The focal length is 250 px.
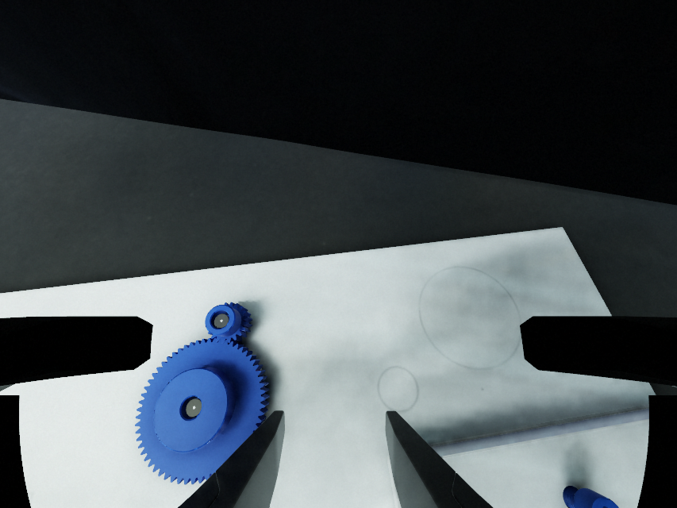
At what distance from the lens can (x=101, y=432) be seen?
0.12 m

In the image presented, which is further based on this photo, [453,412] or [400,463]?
[453,412]

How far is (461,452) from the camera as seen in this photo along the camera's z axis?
11.7 cm

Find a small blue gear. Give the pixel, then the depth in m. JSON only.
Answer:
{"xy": [237, 325], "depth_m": 0.134}

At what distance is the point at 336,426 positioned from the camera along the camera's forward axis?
0.13 meters

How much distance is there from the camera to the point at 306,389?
136 mm

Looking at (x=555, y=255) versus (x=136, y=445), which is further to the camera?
(x=555, y=255)

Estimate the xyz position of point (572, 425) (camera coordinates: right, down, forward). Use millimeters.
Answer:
(119, 87, 130)

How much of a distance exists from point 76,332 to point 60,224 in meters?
0.25

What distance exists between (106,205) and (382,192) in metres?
0.21

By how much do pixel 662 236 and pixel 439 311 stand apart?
18.6 cm

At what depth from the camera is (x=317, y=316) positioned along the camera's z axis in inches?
5.96

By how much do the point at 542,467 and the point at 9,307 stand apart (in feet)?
0.98

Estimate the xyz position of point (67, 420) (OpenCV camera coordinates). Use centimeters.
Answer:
(-13.9, 8.6, 12.6)

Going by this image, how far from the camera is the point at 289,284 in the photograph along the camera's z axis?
15.8cm

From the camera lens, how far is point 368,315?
0.501 feet

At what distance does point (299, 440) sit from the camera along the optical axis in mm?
127

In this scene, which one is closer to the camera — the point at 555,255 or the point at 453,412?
the point at 453,412

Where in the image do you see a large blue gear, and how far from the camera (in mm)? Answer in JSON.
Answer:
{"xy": [230, 389], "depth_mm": 121}
